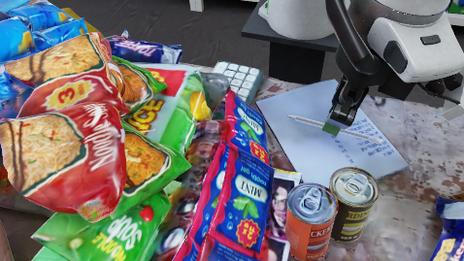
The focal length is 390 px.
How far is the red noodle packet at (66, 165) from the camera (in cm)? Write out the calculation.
Physical size ≈ 10.8 cm
Edges: (7, 177), (125, 155)
Apparent size = √((125 − 7)² + (177 − 155)²) = 120 px
Distance = focal length × physical size / apparent size = 390 × 10.8 / 120 = 35.1 cm
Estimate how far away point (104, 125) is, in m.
0.36
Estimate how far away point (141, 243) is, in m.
0.37
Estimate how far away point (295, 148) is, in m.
0.57
